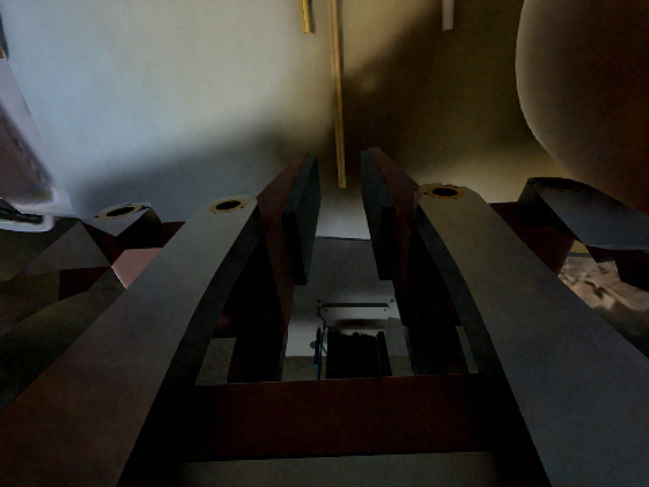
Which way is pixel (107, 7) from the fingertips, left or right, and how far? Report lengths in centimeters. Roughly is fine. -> 9cm to the left
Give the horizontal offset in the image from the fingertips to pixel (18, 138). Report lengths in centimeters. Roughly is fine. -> 17cm to the left
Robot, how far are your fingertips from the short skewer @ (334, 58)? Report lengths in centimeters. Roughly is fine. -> 5cm
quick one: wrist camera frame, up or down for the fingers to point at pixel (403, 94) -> Up
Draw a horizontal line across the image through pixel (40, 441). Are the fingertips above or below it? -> Above
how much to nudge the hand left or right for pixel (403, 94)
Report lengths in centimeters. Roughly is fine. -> 3cm to the right
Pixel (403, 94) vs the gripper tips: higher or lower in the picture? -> Higher
